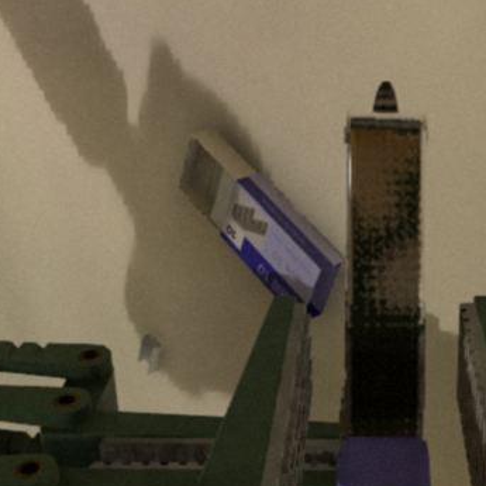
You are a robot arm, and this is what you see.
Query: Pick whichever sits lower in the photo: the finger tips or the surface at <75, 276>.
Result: the finger tips
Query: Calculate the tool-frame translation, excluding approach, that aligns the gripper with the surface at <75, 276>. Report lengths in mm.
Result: left 161mm, down 106mm
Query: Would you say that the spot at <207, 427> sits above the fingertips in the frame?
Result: no
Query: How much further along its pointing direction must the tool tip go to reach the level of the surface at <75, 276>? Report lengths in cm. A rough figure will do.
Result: approximately 28cm
